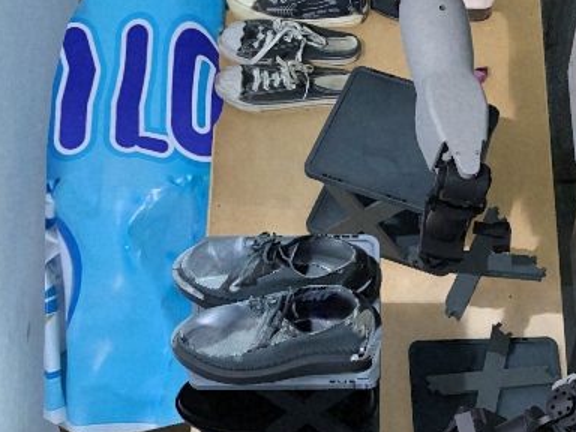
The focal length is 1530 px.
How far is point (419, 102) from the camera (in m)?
2.25
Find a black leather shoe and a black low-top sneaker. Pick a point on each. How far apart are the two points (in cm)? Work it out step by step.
Black leather shoe: at (203, 342), depth ~ 209.0 cm
Black low-top sneaker: at (249, 90), depth ~ 277.3 cm
Gap across the image ~ 43.1 cm
Depth gap = 277.3 - 209.0 = 68.3 cm
Straight-line distance = sqrt(gap across the image**2 + depth gap**2) = sqrt(43.1**2 + 68.3**2) = 80.8 cm
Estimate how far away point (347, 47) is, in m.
2.85
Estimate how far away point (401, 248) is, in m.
2.62
